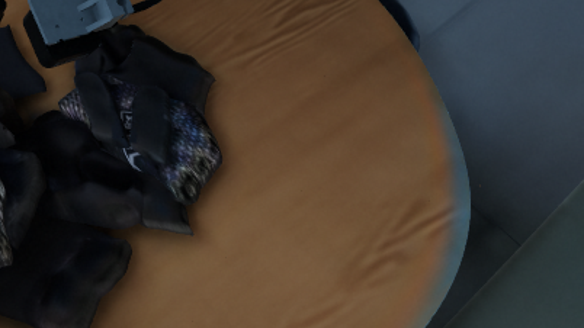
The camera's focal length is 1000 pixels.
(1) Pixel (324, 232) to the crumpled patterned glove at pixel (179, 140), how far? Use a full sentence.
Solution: The real-world distance between pixel (324, 232) and the crumpled patterned glove at pixel (179, 140) is approximately 14.0 centimeters.
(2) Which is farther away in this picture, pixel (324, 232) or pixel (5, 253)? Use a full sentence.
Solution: From the camera's viewpoint, the farther of pixel (324, 232) and pixel (5, 253) is pixel (324, 232).
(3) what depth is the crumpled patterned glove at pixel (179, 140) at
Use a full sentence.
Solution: The picture puts the crumpled patterned glove at pixel (179, 140) at a depth of 80.2 centimeters.
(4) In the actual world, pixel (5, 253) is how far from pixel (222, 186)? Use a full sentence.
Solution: Pixel (5, 253) and pixel (222, 186) sit about 19.6 centimeters from each other.
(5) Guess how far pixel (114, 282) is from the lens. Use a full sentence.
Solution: Along the camera's viewing axis, pixel (114, 282) is 73.4 centimeters out.
